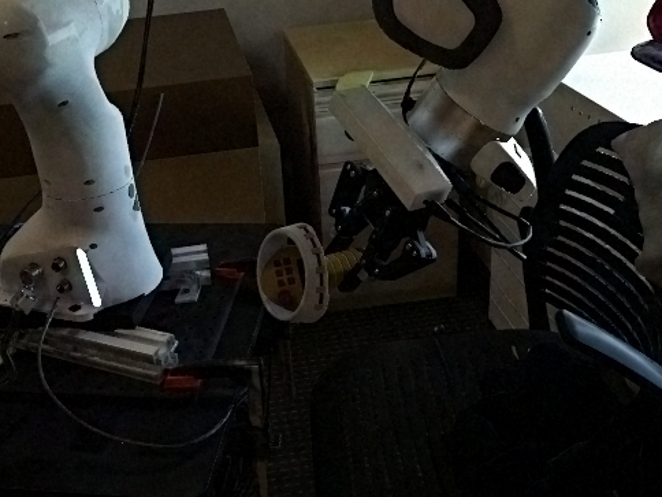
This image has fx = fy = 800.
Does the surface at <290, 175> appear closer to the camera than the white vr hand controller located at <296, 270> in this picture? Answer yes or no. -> No
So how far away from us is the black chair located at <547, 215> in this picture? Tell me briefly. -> It's about 1.31 meters away.
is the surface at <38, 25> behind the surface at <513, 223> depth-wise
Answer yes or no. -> No
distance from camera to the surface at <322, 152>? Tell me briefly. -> The camera is 2.06 meters from the surface at <322, 152>.
